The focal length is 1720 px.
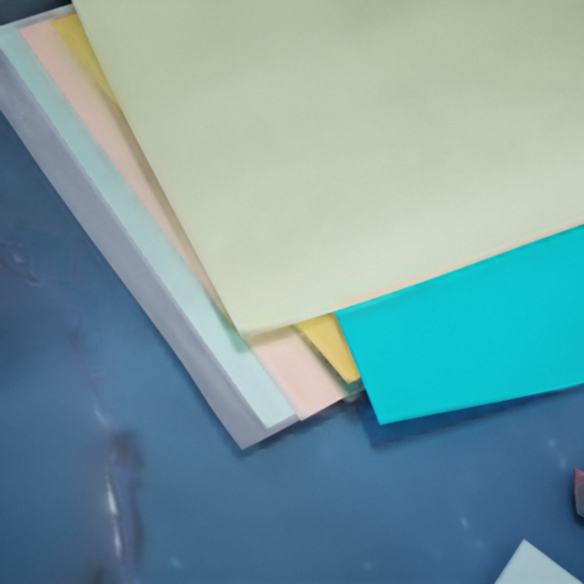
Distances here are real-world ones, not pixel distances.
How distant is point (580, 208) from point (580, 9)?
4.56 inches

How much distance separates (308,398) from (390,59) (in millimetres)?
178

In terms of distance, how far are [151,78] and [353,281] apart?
12.6cm

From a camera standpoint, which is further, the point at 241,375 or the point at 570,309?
the point at 570,309

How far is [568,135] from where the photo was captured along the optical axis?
782 millimetres

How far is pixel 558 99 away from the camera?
0.791m

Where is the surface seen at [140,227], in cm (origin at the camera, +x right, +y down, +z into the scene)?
(-6.2, -2.7, 71.3)

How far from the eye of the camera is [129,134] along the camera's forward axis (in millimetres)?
735

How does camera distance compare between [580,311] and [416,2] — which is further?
[416,2]

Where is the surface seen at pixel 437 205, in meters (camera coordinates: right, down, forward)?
(0.063, -0.037, 0.746)

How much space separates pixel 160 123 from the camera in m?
0.734

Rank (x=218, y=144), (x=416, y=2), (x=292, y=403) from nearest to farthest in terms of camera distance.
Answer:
(x=292, y=403)
(x=218, y=144)
(x=416, y=2)

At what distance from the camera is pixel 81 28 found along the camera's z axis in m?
0.756

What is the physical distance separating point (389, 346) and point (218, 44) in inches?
6.31

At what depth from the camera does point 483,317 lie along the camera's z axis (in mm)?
727

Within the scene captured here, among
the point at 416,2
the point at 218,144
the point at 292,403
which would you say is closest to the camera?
the point at 292,403

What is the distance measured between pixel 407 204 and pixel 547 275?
6.8 cm

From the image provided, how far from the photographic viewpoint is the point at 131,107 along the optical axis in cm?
73.5

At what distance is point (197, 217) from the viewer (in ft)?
2.339

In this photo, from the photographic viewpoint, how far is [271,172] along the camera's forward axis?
73.4 centimetres

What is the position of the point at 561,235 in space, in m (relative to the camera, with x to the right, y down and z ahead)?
(0.118, -0.025, 0.757)

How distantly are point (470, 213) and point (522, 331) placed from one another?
5.7cm
